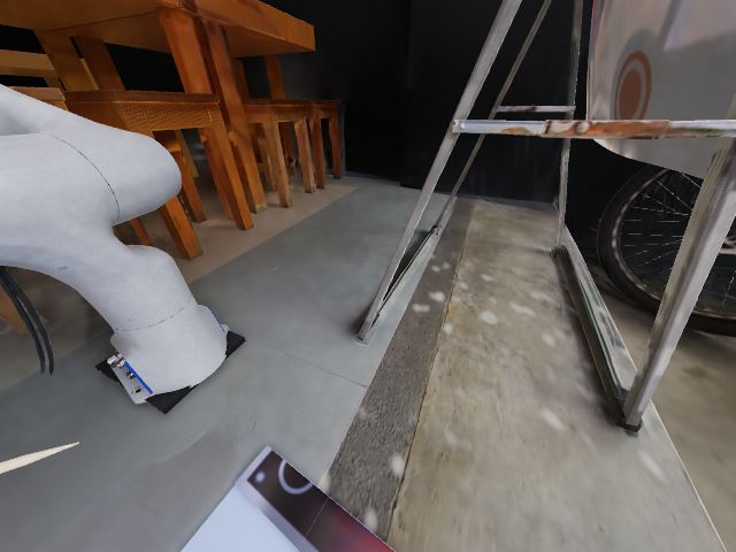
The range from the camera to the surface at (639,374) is 0.332 meters.
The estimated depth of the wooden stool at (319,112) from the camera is 1.329 meters.
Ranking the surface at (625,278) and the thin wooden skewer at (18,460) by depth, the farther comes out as the surface at (625,278).
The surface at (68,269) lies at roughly 0.282 meters from the camera.
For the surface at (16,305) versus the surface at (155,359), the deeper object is the surface at (155,359).
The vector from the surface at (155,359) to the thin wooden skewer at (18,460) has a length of 0.368 meters.
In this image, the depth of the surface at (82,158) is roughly 0.272 meters.
